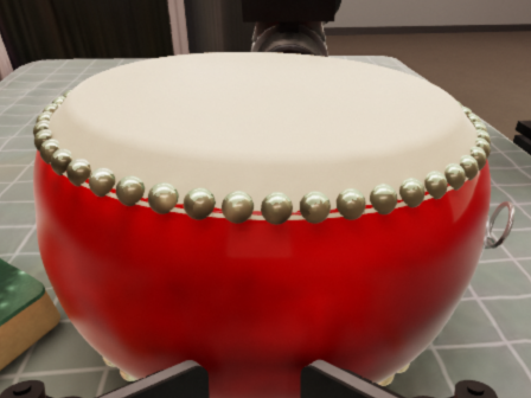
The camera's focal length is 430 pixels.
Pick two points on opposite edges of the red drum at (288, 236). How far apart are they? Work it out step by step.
Actual span ≈ 22.5 cm
Endpoints: (36, 236), (507, 236)
Span in pixels = 507 - 36 = 471 px
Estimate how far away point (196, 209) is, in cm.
13.7
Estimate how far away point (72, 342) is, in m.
0.260
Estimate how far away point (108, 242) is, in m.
0.151
